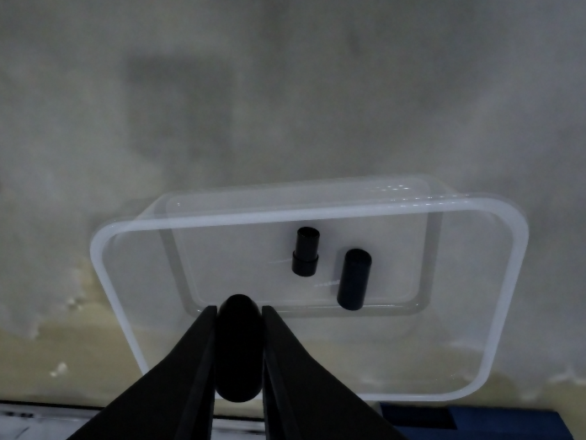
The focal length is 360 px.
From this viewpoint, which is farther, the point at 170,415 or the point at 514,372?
the point at 514,372

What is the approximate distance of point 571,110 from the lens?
16.5 centimetres

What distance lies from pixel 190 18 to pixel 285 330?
0.125 m

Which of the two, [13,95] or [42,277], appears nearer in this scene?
[13,95]

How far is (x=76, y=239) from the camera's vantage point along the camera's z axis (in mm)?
201

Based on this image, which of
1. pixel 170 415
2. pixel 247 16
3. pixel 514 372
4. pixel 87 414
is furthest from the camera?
pixel 87 414

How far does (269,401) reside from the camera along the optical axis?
96 millimetres

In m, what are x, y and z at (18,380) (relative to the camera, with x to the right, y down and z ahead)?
(-0.227, 0.131, 0.283)

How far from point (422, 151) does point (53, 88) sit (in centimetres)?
17.4

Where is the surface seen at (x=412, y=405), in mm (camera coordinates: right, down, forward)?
(84, 133, 290)

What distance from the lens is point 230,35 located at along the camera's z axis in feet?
0.467

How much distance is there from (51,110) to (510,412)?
1.131 feet

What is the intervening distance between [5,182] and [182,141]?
105mm

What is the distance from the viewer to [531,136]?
17.2 cm

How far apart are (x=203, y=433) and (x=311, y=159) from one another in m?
0.122

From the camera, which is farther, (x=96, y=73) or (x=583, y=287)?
(x=583, y=287)

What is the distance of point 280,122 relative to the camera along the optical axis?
0.164 m

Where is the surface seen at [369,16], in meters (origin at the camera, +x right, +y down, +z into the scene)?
(0.029, -0.080, 0.141)

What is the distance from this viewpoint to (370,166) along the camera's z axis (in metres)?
0.178

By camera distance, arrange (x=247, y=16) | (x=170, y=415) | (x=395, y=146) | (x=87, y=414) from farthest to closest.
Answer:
1. (x=87, y=414)
2. (x=395, y=146)
3. (x=247, y=16)
4. (x=170, y=415)

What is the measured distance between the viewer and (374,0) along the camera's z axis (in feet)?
0.452

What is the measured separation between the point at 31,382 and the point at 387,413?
280 millimetres

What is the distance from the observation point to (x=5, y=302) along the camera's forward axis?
0.759 ft
